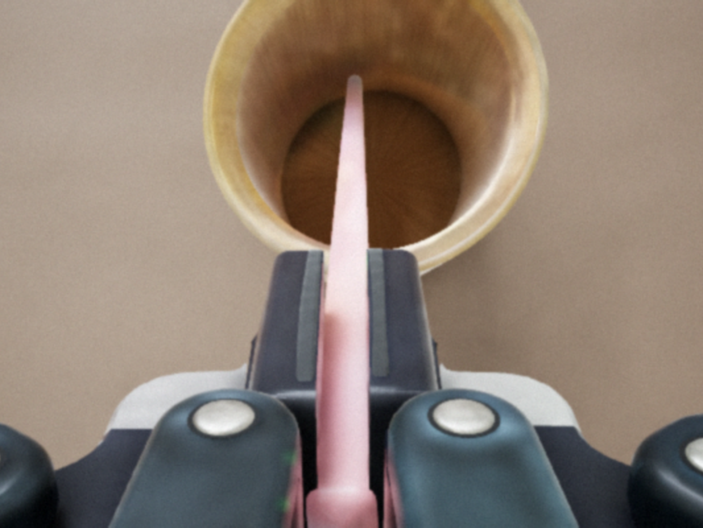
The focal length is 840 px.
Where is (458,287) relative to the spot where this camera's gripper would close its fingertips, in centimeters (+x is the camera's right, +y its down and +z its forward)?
(4.2, 0.1, 21.2)

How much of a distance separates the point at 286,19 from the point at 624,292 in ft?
0.594

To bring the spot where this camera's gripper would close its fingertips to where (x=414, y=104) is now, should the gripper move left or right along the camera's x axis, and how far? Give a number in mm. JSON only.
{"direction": "right", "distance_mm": 24}

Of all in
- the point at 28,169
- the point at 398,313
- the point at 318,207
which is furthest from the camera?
the point at 28,169

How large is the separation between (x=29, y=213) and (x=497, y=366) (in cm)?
19.1

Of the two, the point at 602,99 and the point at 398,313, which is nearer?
the point at 398,313

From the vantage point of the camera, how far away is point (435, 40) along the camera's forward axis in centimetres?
24.1

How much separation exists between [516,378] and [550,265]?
0.249 meters

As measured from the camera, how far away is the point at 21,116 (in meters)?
0.331

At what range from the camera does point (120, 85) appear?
1.086 feet

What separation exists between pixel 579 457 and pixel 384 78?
239 mm

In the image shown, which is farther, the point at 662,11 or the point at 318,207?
the point at 662,11

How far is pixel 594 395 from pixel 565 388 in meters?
0.011

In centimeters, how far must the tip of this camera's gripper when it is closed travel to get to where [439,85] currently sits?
17.8

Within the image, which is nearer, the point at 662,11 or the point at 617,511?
the point at 617,511

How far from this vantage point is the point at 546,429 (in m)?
0.075

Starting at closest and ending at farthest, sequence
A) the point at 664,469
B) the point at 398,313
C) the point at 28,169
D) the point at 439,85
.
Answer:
the point at 664,469 < the point at 398,313 < the point at 439,85 < the point at 28,169

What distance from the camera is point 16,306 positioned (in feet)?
1.071

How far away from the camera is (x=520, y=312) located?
0.324 m

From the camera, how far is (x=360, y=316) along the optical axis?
11.1cm

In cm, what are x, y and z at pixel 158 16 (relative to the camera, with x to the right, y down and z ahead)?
(-7.6, -9.8, 33.2)

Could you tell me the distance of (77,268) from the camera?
1.073 feet

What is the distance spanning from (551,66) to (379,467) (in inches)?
11.02

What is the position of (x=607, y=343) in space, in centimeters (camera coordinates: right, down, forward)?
(9.8, 3.1, 32.3)

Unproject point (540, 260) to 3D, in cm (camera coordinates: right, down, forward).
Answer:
(7.3, -0.1, 32.5)

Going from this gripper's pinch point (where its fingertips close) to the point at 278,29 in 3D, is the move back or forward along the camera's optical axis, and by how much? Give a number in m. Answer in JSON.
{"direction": "forward", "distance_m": 0.099}

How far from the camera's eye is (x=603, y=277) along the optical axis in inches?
12.77
